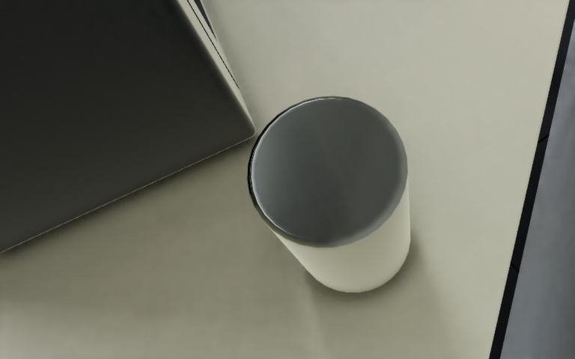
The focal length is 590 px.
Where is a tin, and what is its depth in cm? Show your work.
Pixel: (305, 177)
Endpoints: (250, 197), (408, 191)
Size in the image = √((408 - 250)² + (197 - 191)²) = 158 px
Actual size ≈ 4.8 cm
Distance = focal length · actual size / size in the image = 590 · 4.8 / 158 = 17.9 cm
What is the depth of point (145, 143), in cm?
25.3
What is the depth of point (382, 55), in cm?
28.8
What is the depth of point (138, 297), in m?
0.271
